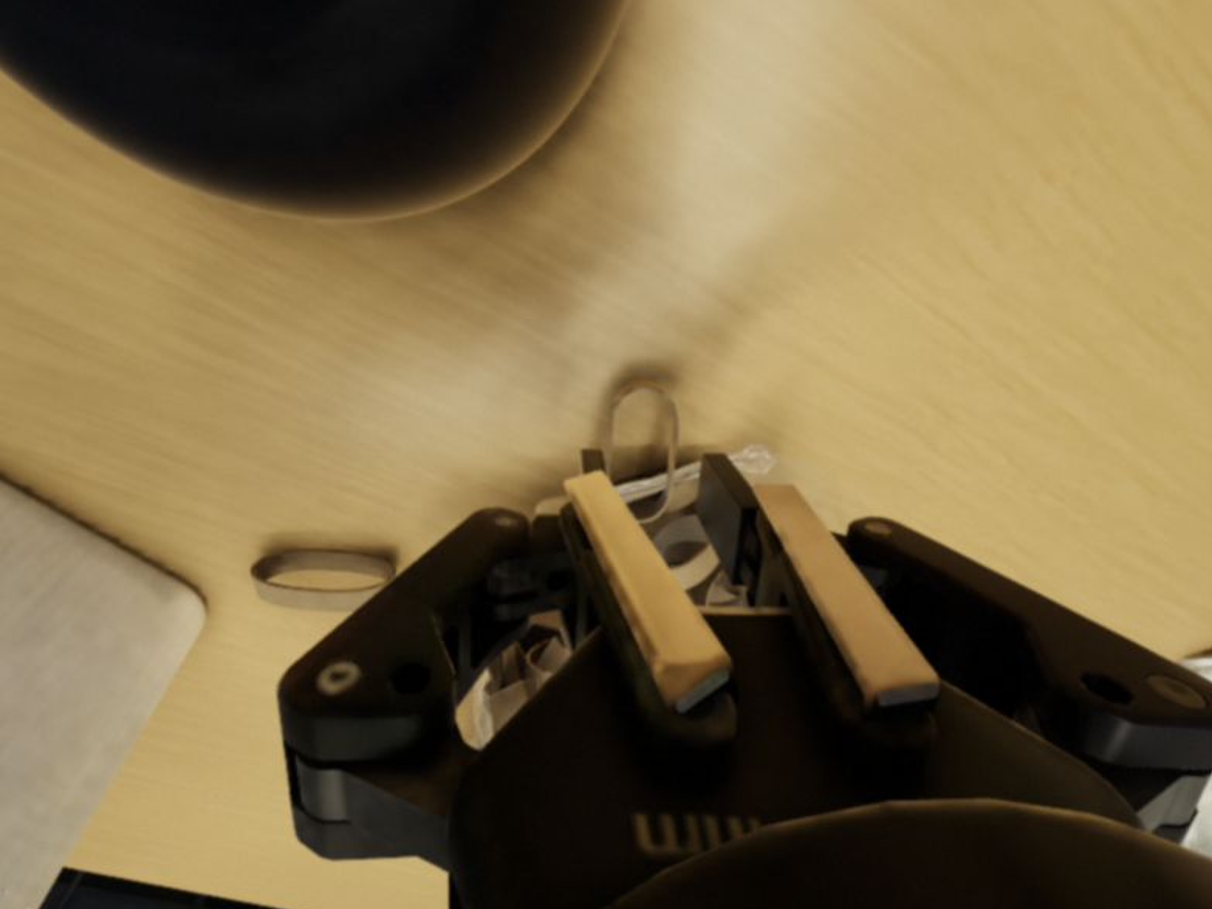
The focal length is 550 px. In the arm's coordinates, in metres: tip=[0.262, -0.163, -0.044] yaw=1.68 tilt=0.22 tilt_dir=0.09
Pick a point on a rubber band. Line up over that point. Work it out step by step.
Rubber band: pixel (311, 596)
Spot straight below the gripper: (634, 406)
Offset right in the picture: about -0.128 m
Offset up in the picture: about -0.083 m
Picture right, in the arm's axes = (cos(yaw), sin(yaw)) = (cos(1.68), sin(1.68)) = (-0.109, 0.994)
Picture up, in the arm's axes = (-sin(yaw), cos(yaw)) = (-0.994, -0.109)
Move = offset right * picture right + offset up * picture up = -0.128 * (-0.109, 0.994) + (-0.083) * (-0.994, -0.109) = (0.096, -0.118) m
New position = tip + move = (0.262, -0.163) + (0.096, -0.118) = (0.358, -0.281) m
Distance to move = sqrt(0.096^2 + (-0.118)^2) = 0.152 m
Already lined up (within 0.02 m)? 0.152 >= 0.02, so no
